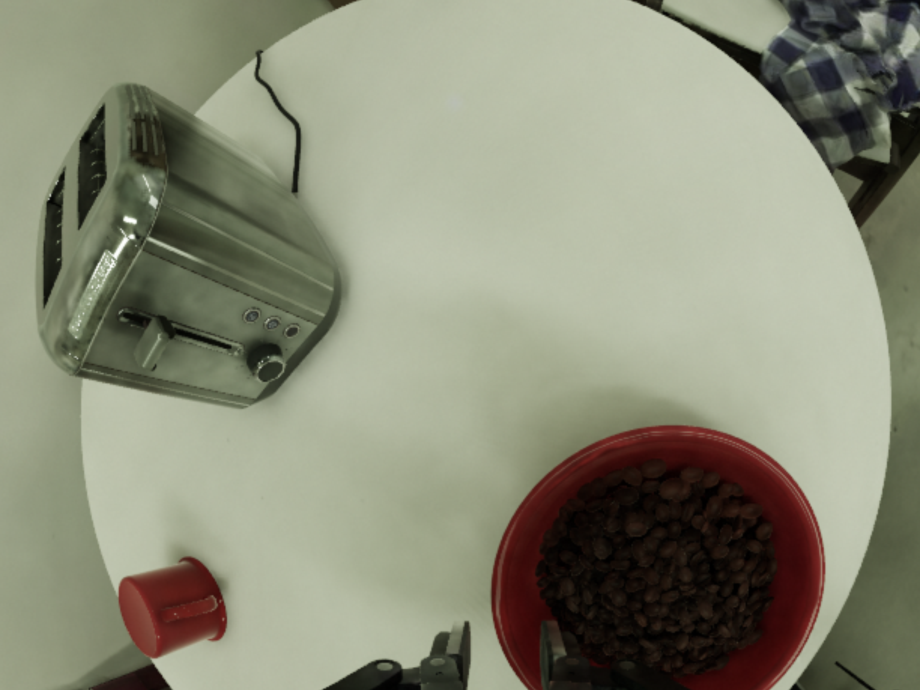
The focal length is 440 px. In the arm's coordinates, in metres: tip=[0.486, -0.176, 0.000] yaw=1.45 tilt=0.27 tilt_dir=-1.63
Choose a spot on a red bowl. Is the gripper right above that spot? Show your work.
Red bowl: pixel (525, 620)
Where the gripper would land: (521, 609)
Offset right in the image ≈ 0.002 m
Offset up in the image ≈ -0.006 m
Image right, in the arm's axes = (cos(yaw), sin(yaw)) = (cos(1.45), sin(1.45)) = (0.121, 0.993)
Image up, in the arm's axes = (-sin(yaw), cos(yaw)) = (-0.993, 0.121)
Move = offset right · image right + offset up · image up = 0.002 · (0.121, 0.993) + (-0.006) · (-0.993, 0.121) = (0.006, 0.001) m
New position = tip + move = (0.486, -0.176) + (0.006, 0.001) = (0.492, -0.175) m
Distance to move = √(0.006² + 0.001²) = 0.006 m
Lined up (within 0.02 m)? 0.006 < 0.02, so yes
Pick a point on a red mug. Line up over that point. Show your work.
Red mug: pixel (161, 599)
Where the gripper would land: (521, 609)
Offset right in the image ≈ -0.312 m
Offset up in the image ≈ -0.061 m, after correcting for the viewing angle (in raw pixels, the point is above the landing spot)
Image right, in the arm's axes = (cos(yaw), sin(yaw)) = (cos(1.45), sin(1.45)) = (0.121, 0.993)
Image up, in the arm's axes = (-sin(yaw), cos(yaw)) = (-0.993, 0.121)
Move = offset right · image right + offset up · image up = -0.312 · (0.121, 0.993) + (-0.061) · (-0.993, 0.121) = (0.023, -0.317) m
New position = tip + move = (0.486, -0.176) + (0.023, -0.317) = (0.509, -0.493) m
Distance to move = √(0.023² + (-0.317)²) = 0.318 m
Already lined up (within 0.02 m)? 0.318 ≥ 0.02, so no
